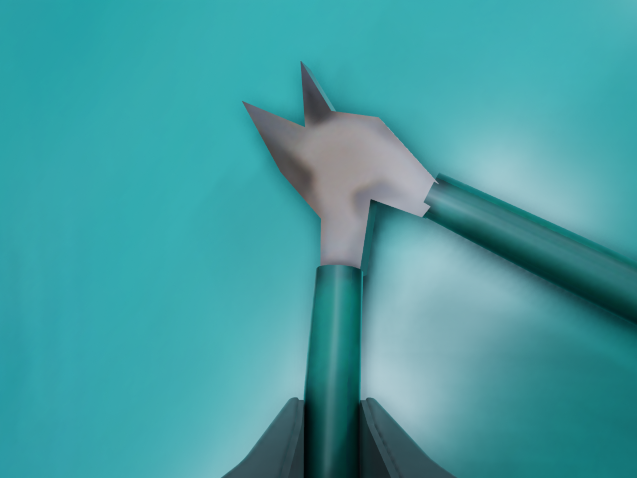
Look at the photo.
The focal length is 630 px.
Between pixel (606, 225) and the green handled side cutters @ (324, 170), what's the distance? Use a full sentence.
As the crow flies, pixel (606, 225) to the green handled side cutters @ (324, 170) is 2.6 inches.
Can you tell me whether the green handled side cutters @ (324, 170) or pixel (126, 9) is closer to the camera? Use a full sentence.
The nearer to the camera, of the green handled side cutters @ (324, 170) and pixel (126, 9), is the green handled side cutters @ (324, 170).
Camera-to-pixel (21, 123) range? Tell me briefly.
Pixel (21, 123) appears at a camera distance of 6.9 inches.
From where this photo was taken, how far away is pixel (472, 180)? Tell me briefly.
The camera sees pixel (472, 180) at a depth of 5.9 inches.
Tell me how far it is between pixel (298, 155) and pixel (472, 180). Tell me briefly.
The distance from pixel (298, 155) to pixel (472, 180) is 1.7 inches.
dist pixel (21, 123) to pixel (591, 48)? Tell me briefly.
The estimated distance from pixel (591, 48) to pixel (21, 123) is 5.9 inches.
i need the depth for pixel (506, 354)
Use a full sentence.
From the viewpoint of this photo, pixel (506, 354) is 5.6 inches away.
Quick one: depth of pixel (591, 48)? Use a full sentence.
Seen from the camera, pixel (591, 48) lies at a depth of 5.9 inches.
